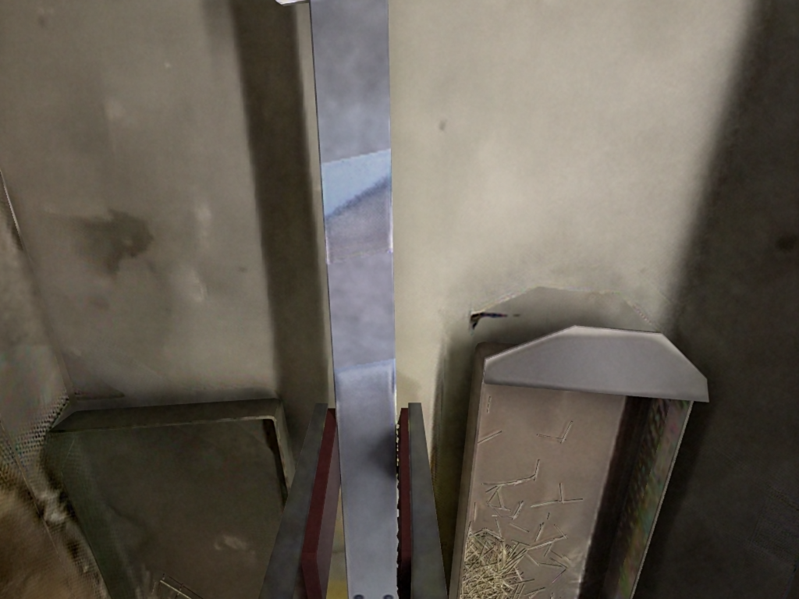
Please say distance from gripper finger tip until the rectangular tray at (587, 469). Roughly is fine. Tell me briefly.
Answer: 0.10 m, roughly.
